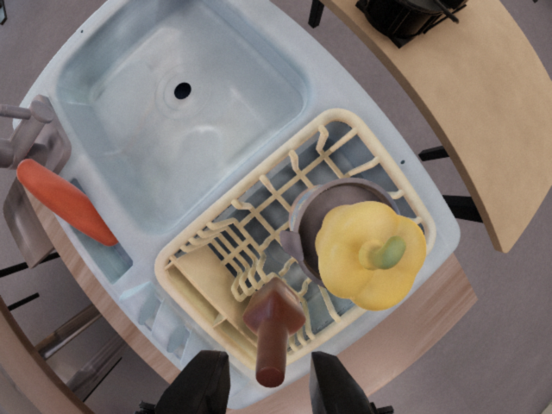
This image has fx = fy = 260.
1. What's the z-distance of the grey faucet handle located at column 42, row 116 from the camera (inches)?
5.0 in
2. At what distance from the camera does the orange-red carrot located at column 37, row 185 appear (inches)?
5.4 in
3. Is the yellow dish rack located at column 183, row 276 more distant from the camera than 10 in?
nope
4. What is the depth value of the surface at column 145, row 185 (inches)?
8.7 in
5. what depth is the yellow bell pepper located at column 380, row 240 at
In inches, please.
3.8 in
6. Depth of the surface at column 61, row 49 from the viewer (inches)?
6.6 in
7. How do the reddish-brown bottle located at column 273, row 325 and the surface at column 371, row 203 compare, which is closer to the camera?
the surface at column 371, row 203
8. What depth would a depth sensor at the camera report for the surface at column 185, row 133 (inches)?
9.0 in
